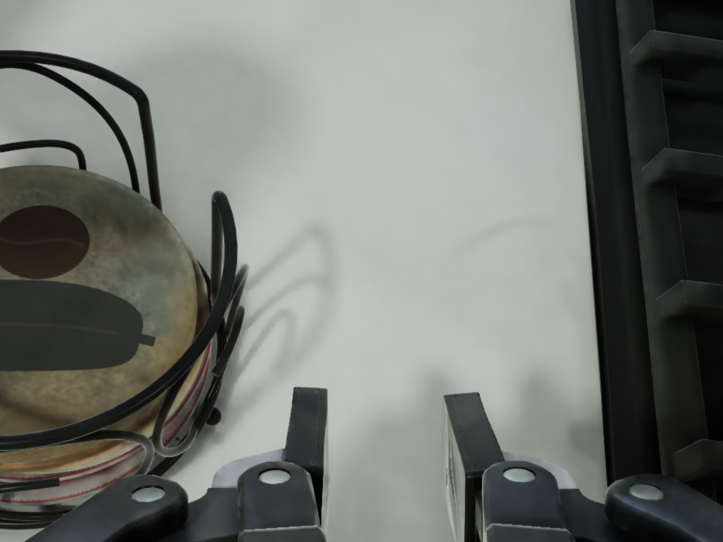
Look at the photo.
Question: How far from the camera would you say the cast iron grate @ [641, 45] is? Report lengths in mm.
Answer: Approximately 387 mm.

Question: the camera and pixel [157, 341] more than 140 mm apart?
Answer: Yes.

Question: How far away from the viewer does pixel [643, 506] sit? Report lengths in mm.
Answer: Close to 143 mm.

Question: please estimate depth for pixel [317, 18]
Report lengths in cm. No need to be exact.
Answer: Around 41 cm.

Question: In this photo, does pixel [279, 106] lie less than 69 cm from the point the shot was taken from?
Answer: Yes.

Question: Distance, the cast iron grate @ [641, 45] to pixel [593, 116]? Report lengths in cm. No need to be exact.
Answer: Close to 3 cm.

